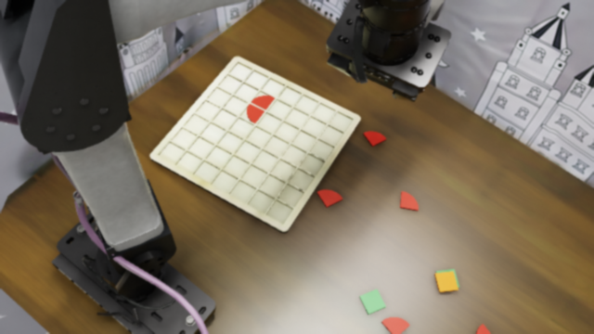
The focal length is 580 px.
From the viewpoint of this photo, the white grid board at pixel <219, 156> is 80.9cm away.
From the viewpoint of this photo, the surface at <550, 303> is 73.6cm away.
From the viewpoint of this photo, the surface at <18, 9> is 35.0cm away.
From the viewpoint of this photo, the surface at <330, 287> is 72.8cm away.
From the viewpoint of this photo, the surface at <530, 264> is 76.1cm away.
